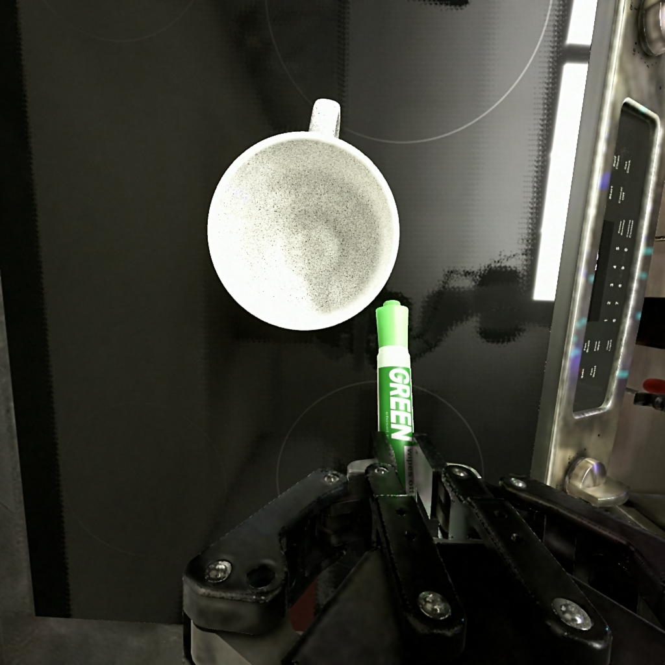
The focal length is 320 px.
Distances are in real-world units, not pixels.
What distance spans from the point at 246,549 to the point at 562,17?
41.4 cm

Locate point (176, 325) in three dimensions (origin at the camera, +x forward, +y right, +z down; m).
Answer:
(0.304, -0.147, -0.006)

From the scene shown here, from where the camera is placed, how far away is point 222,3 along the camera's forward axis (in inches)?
10.44

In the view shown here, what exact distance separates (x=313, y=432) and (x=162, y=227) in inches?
9.30

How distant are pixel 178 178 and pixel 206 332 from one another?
0.138 m

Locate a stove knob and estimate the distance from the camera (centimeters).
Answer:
(591,471), 31.8 centimeters

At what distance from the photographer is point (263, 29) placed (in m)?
0.267

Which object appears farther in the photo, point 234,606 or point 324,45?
point 324,45

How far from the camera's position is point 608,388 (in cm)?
35.0

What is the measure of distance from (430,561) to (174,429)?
0.308m

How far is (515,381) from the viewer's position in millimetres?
306

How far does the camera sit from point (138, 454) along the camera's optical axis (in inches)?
12.73

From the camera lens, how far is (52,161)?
0.285 metres

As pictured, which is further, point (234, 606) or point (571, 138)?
point (571, 138)

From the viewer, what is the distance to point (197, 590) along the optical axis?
6.8cm

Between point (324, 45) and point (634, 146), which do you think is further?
point (634, 146)

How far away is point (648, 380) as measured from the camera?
0.507m

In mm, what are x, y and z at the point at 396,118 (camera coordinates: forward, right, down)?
(275, 54, -182)
